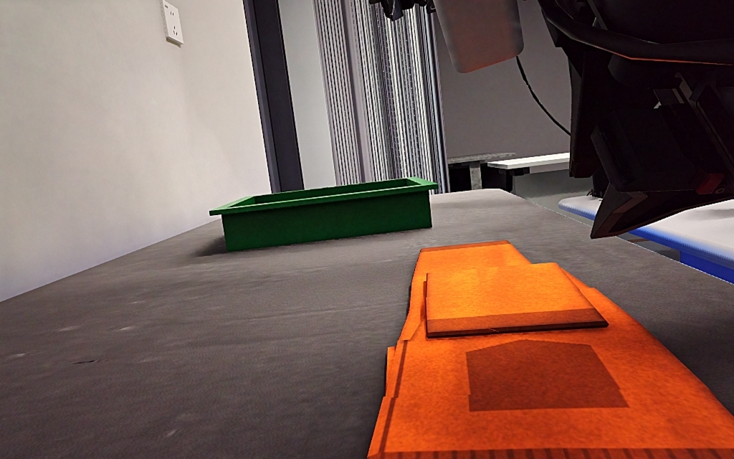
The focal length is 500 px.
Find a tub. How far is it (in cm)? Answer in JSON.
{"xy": [355, 211], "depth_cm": 80.1}
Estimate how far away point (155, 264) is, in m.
0.781
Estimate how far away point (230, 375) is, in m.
0.322
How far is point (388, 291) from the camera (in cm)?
47.2
